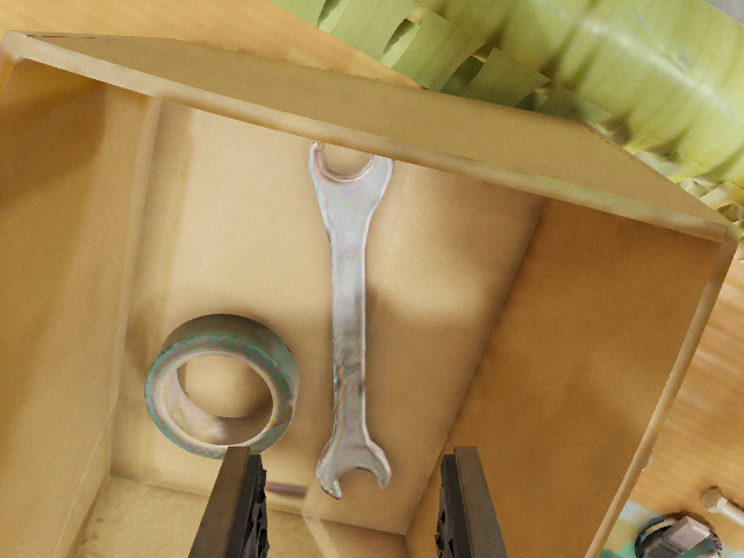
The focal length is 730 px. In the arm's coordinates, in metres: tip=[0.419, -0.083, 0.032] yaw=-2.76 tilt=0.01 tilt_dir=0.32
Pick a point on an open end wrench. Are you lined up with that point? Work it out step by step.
Open end wrench: pixel (344, 215)
Where the gripper would land: (363, 255)
Offset right in the picture: about -0.006 m
Offset up in the picture: about 0.014 m
Picture right, in the arm's axes = (cos(yaw), sin(yaw)) = (cos(-2.76), sin(-2.76)) = (-0.928, -0.372)
Picture up, in the arm's axes = (-sin(yaw), cos(yaw)) = (0.372, -0.928)
Move = offset right * picture right + offset up * picture up = -0.006 * (-0.928, -0.372) + 0.014 * (0.372, -0.928) = (0.011, -0.011) m
Goal = tip + move = (0.419, -0.083) + (0.011, -0.011) = (0.430, -0.094) m
Length of the move = sqrt(0.011^2 + (-0.011)^2) = 0.016 m
Lined up (within 0.02 m)? 0.016 < 0.02, so yes
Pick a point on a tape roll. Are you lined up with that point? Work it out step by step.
Tape roll: pixel (161, 400)
Where the gripper would land: (363, 255)
Offset right in the picture: about -0.069 m
Offset up in the picture: about -0.049 m
Picture right, in the arm's axes = (cos(yaw), sin(yaw)) = (cos(-2.76), sin(-2.76)) = (-0.928, -0.372)
Picture up, in the arm's axes = (-sin(yaw), cos(yaw)) = (0.372, -0.928)
Move = offset right * picture right + offset up * picture up = -0.069 * (-0.928, -0.372) + (-0.049) * (0.372, -0.928) = (0.046, 0.071) m
Goal = tip + move = (0.419, -0.083) + (0.046, 0.071) = (0.465, -0.012) m
Length of the move = sqrt(0.046^2 + 0.071^2) = 0.085 m
Lined up (within 0.02 m)? 0.085 >= 0.02, so no
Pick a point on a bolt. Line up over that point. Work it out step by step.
Bolt: pixel (717, 500)
Where the gripper would land: (363, 255)
Offset right in the picture: about 0.147 m
Offset up in the picture: about -0.117 m
Picture right, in the arm's axes = (cos(yaw), sin(yaw)) = (cos(-2.76), sin(-2.76)) = (-0.928, -0.372)
Picture up, in the arm's axes = (-sin(yaw), cos(yaw)) = (0.372, -0.928)
Move = offset right * picture right + offset up * picture up = 0.147 * (-0.928, -0.372) + (-0.117) * (0.372, -0.928) = (-0.180, 0.054) m
Goal = tip + move = (0.419, -0.083) + (-0.180, 0.054) = (0.239, -0.029) m
Length of the move = sqrt((-0.180)^2 + 0.054^2) = 0.188 m
Lined up before the move (within 0.02 m)? 0.188 >= 0.02, so no
